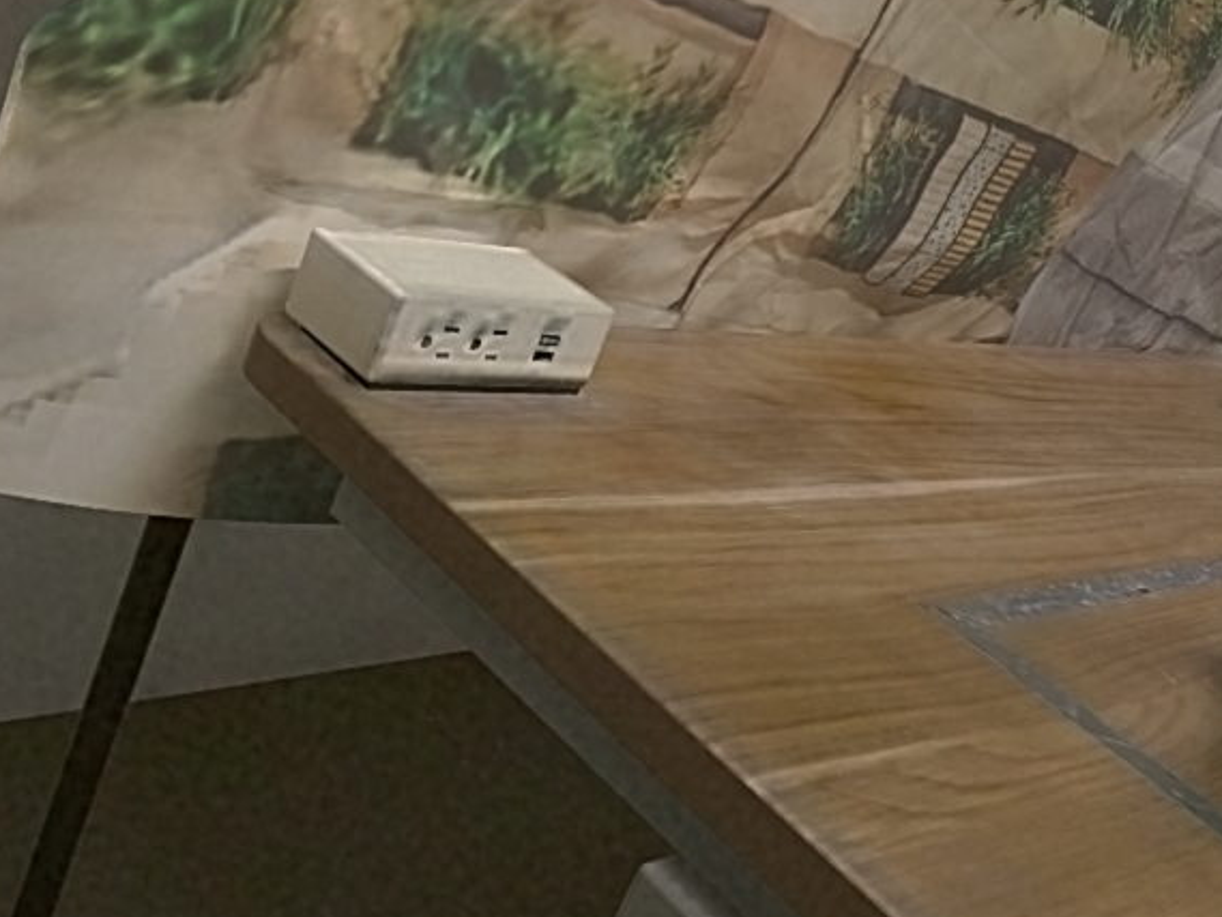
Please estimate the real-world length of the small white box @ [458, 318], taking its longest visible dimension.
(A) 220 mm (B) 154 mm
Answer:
(B) 154 mm
